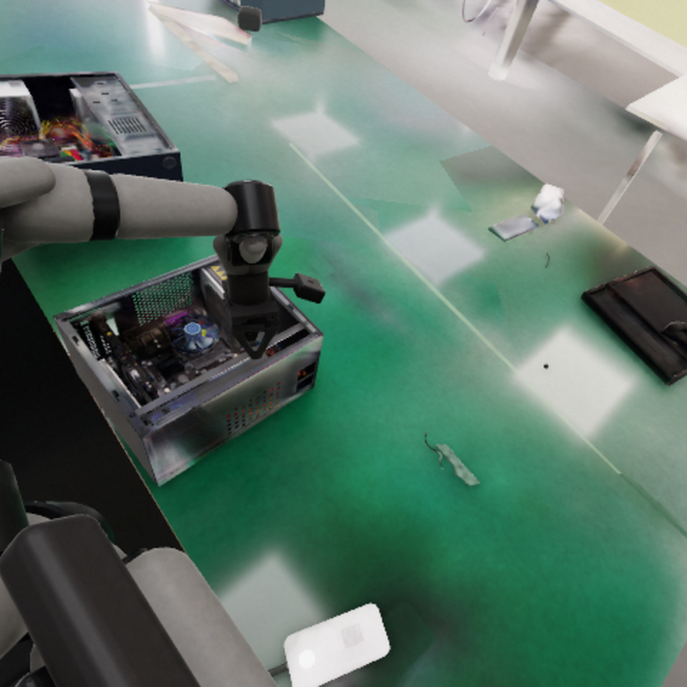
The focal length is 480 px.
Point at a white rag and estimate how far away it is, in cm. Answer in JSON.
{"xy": [551, 199], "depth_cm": 167.6}
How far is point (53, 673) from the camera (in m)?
0.214
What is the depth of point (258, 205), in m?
0.540
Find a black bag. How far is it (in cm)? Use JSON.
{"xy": [683, 334], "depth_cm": 134.5}
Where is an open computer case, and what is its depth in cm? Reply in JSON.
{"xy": [146, 407], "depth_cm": 72.8}
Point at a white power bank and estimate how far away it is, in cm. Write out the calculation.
Position in the image: (365, 629)
Opposite edges: (289, 666), (384, 628)
Size in pixels = √((384 - 289)² + (666 - 628)²) = 102 px
Physical size ≈ 14.8 cm
Depth = focal length × physical size / size in pixels = 480 × 14.8 / 102 = 69.6 cm
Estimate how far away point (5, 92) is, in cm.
114.6
